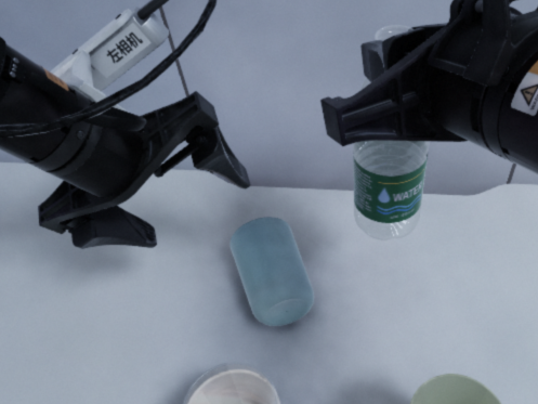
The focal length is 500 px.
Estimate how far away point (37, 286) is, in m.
0.58
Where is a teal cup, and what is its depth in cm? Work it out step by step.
Pixel: (275, 270)
Edges: (254, 219), (290, 322)
Span in the image = √((290 − 254)² + (322 − 219)²) = 109 px
Real span ≈ 11.7 cm
Distance from the camera = focal length × real span ÷ span in the image = 500 × 11.7 ÷ 109 = 53.7 cm
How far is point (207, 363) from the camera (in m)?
0.52
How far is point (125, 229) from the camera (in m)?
0.43
